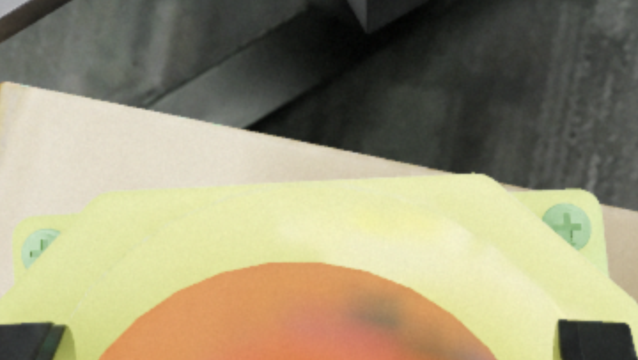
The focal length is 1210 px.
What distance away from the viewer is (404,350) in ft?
0.326

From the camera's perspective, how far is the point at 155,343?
0.326 ft

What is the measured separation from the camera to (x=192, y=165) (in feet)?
0.782

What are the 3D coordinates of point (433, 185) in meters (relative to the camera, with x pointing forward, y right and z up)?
(0.129, 0.012, -0.001)

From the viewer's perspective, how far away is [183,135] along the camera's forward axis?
239 mm

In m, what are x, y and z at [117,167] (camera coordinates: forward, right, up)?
(0.239, -0.040, 0.002)

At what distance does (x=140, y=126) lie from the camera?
24.0 centimetres

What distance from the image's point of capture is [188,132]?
0.784 ft

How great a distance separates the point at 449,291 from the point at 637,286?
118mm

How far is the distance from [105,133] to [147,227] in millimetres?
115

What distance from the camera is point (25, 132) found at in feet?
0.788

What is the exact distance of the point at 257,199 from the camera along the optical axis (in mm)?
127

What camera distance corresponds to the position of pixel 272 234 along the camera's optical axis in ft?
0.414

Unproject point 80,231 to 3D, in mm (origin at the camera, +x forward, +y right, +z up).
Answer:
(128, -25, -5)

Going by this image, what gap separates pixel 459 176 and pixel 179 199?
30 millimetres
